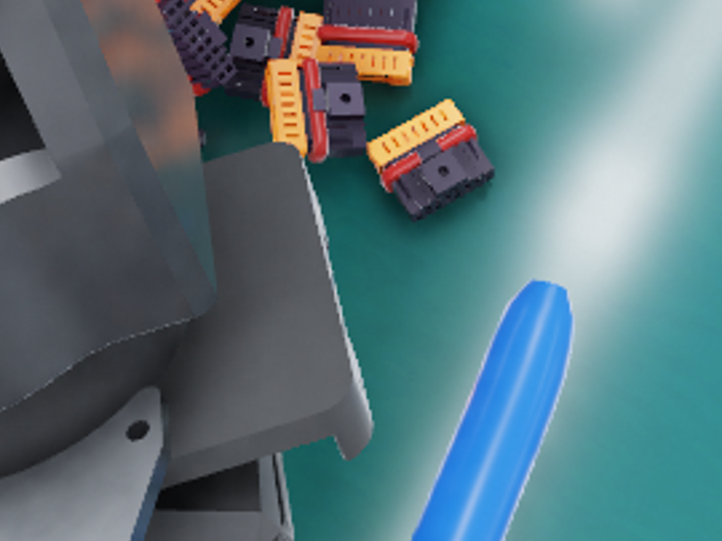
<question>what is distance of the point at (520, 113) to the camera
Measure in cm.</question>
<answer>About 35.9 cm.</answer>
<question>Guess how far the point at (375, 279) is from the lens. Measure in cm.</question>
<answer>I'd estimate 34.6 cm.</answer>
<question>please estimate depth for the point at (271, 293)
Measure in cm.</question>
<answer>About 16.3 cm.</answer>
